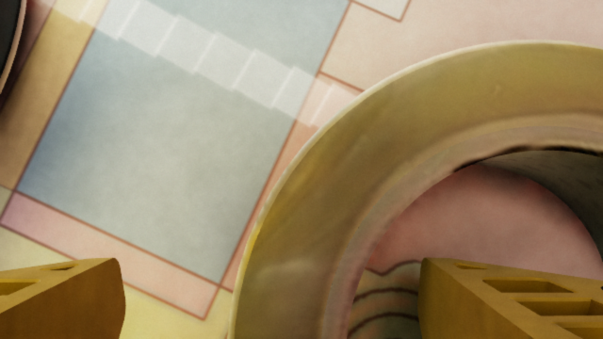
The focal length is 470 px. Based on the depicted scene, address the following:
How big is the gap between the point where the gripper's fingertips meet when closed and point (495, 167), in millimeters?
69

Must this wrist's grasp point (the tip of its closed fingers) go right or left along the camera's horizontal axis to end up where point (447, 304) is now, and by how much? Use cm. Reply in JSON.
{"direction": "right", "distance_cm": 3.1}

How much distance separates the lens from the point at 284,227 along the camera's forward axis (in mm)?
84

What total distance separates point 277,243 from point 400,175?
0.026 metres

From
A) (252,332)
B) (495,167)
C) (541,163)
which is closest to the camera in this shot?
(252,332)

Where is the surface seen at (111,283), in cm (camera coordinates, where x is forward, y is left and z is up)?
(9.4, 3.8, -2.3)

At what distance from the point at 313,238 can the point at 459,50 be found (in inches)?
1.76

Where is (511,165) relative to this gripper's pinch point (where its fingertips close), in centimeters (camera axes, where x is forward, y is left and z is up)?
(1.8, -5.9, 2.4)

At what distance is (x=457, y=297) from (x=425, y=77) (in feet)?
0.129

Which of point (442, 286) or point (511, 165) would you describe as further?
point (511, 165)

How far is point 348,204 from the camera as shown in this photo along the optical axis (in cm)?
8.4

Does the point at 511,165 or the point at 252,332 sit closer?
the point at 252,332

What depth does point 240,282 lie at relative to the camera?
0.275ft

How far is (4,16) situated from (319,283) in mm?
103

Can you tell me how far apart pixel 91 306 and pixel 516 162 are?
9.7 cm

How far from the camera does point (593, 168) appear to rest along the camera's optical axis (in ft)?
0.309

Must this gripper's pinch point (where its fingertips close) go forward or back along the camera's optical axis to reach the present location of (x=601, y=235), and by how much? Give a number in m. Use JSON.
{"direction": "forward", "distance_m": 0.021}

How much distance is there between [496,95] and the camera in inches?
3.39

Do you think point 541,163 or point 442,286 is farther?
point 541,163

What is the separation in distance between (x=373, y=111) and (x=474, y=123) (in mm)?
19

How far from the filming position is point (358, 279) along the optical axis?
0.273 ft

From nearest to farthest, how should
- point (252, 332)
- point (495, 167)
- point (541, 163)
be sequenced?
point (252, 332)
point (541, 163)
point (495, 167)

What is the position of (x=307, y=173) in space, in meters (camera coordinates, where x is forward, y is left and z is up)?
(0.085, -0.001, -0.001)

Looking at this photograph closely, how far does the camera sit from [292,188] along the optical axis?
0.278 ft

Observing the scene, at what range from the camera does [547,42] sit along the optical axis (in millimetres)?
87

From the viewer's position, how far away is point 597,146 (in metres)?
0.085

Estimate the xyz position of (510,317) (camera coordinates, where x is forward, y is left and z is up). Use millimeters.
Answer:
(55, -25, -17)
